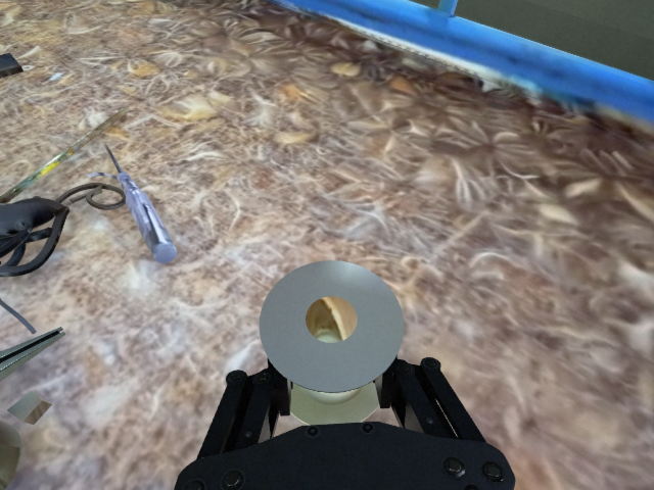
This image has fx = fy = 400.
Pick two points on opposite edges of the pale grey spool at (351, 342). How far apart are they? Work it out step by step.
Actual size ~ 4.9 cm
Edge pixels: (261, 342), (401, 342)
Size in pixels = 401 - 261 = 140 px
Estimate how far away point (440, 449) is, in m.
0.112
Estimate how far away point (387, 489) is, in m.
0.103
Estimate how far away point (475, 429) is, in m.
0.121
